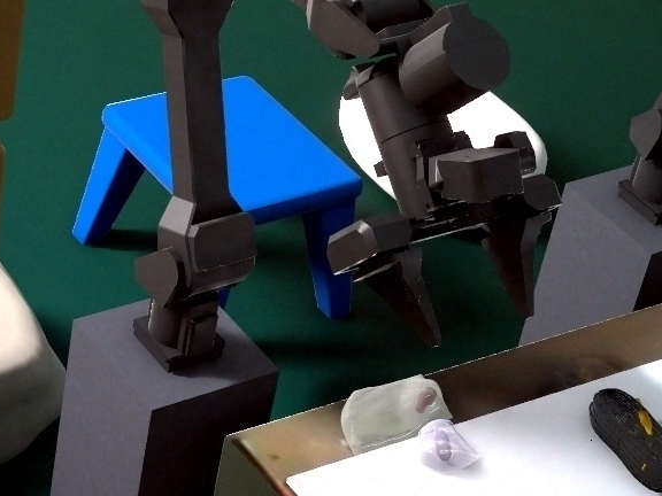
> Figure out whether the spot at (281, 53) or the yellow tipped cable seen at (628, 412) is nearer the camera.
The yellow tipped cable seen at (628, 412)
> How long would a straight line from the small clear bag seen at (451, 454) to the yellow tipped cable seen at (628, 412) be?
0.6 ft
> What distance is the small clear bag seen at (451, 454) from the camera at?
5.9 ft
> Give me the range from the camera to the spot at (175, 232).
5.8 ft
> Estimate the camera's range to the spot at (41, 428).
7.3 ft
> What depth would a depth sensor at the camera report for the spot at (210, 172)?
5.8 ft
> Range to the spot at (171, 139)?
5.8 ft
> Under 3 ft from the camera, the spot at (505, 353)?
Nope
